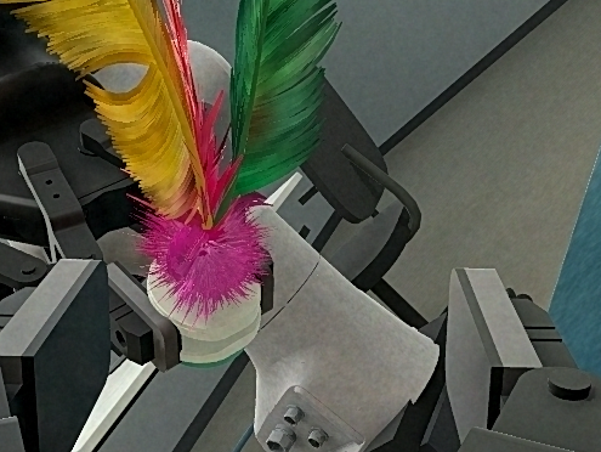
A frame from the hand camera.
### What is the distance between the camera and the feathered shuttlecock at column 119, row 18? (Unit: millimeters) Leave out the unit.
236

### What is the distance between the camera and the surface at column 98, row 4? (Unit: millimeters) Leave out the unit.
228

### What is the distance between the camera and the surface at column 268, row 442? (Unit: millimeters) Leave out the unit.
868

